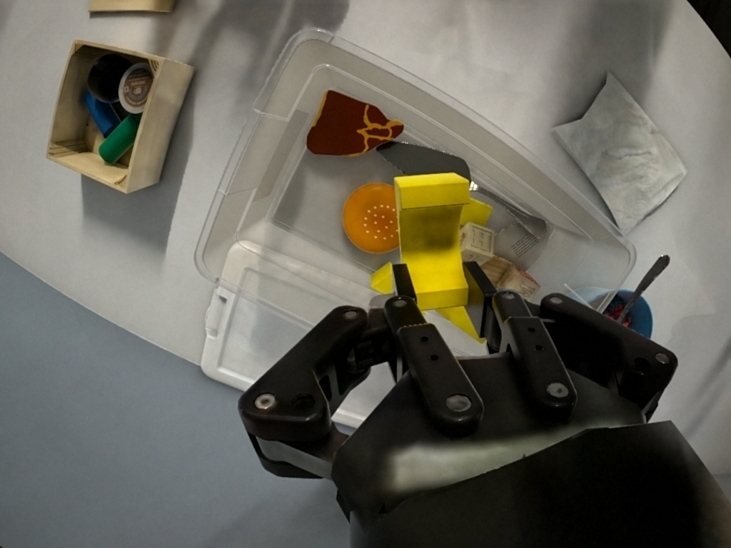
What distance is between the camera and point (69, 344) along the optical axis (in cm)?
32.9

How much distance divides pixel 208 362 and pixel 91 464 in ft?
0.66

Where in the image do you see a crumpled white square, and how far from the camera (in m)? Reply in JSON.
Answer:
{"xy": [600, 148], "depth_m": 0.311}

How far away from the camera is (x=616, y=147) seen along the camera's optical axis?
0.31 meters

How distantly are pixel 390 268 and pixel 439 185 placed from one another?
21.2 centimetres

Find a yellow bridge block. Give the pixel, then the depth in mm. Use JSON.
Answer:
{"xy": [424, 245], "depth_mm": 169}

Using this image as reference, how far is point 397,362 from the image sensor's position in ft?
0.36

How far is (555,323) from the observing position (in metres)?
0.12

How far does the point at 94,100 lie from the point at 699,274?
850 mm

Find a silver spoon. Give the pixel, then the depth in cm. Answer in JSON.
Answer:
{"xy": [647, 280], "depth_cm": 30.1}

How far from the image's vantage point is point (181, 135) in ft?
1.03

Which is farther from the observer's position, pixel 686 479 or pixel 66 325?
pixel 66 325

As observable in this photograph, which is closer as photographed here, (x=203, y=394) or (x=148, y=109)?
(x=148, y=109)

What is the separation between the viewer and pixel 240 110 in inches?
12.05

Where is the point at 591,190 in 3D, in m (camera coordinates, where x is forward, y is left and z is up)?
(0.335, -0.258, 0.096)

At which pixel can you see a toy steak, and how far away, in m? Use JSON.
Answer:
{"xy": [342, 128], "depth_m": 0.301}

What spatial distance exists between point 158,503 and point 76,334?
0.26 metres

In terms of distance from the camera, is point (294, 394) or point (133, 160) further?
point (133, 160)

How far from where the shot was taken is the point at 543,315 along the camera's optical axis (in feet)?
0.40

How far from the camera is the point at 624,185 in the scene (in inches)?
12.91

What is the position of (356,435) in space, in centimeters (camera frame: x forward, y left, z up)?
(7.5, 0.2, -3.7)
